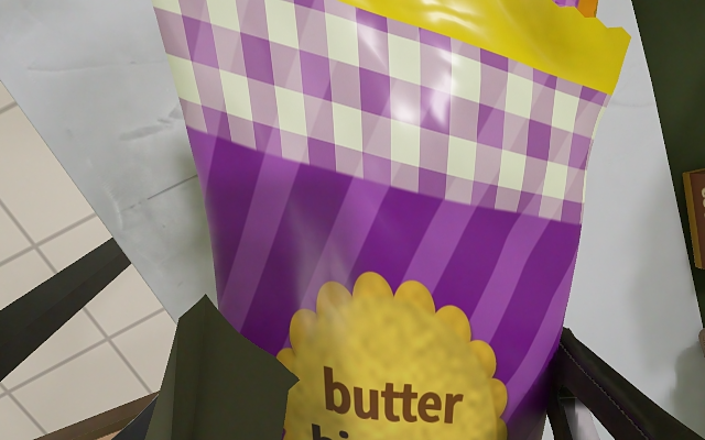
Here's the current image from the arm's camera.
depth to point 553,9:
3 inches
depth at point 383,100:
3 inches
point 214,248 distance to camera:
4 inches
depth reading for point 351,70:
3 inches
